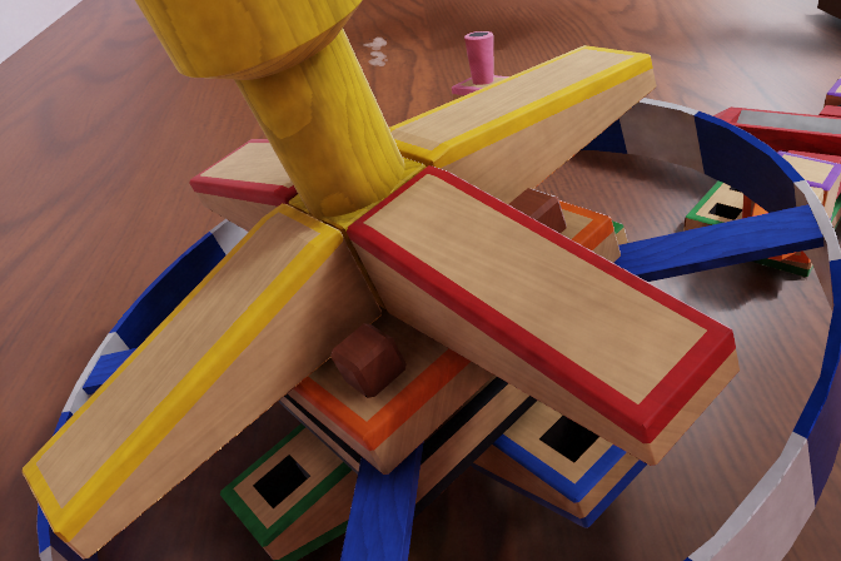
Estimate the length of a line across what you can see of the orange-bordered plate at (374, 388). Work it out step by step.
Physical size: about 3.4 cm
Edge pixels: (345, 338), (435, 430)
Size in the image = sqrt((435 - 345)^2 + (430 - 338)^2) = 129 px
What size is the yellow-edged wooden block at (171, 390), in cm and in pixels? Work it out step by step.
Physical size: about 9.7 cm
Edge pixels: (37, 502), (347, 245)
Size in the image = sqrt((347 - 37)^2 + (502 - 245)^2) = 403 px
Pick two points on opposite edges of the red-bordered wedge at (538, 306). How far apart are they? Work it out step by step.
Physical size: about 3.7 cm
Edge pixels: (498, 376), (576, 243)
Size in the image = sqrt((576 - 498)^2 + (376 - 243)^2) = 154 px
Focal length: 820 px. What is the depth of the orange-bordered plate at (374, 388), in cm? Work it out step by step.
Distance = focal length * physical size / size in the image = 820 * 3.4 / 129 = 21.6 cm
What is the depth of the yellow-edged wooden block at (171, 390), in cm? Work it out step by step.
Distance = focal length * physical size / size in the image = 820 * 9.7 / 403 = 19.7 cm
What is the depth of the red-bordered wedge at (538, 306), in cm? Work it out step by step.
Distance = focal length * physical size / size in the image = 820 * 3.7 / 154 = 19.7 cm
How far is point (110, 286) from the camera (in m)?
0.387
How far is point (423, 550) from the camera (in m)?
0.257
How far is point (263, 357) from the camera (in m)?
0.211
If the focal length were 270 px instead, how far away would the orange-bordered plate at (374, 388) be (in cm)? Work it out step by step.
Distance = focal length * physical size / size in the image = 270 * 3.4 / 129 = 7.1 cm
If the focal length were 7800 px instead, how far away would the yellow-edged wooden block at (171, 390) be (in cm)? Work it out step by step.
Distance = focal length * physical size / size in the image = 7800 * 9.7 / 403 = 187.7 cm
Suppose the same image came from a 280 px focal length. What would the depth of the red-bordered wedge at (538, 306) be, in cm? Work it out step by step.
Distance = focal length * physical size / size in the image = 280 * 3.7 / 154 = 6.7 cm
